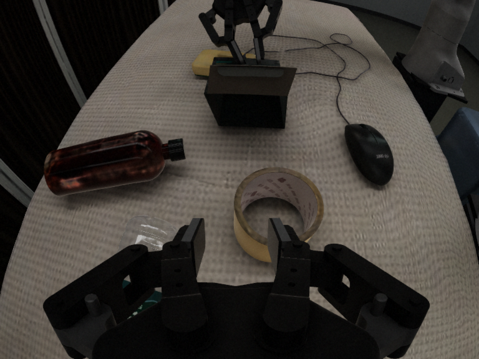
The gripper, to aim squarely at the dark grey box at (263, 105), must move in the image up.
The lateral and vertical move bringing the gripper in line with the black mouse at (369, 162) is eighteen centimetres right and three centimetres up.
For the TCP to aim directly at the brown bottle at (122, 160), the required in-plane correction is thirteen centimetres left and three centimetres up.
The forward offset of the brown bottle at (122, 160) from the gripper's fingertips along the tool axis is twelve centimetres.
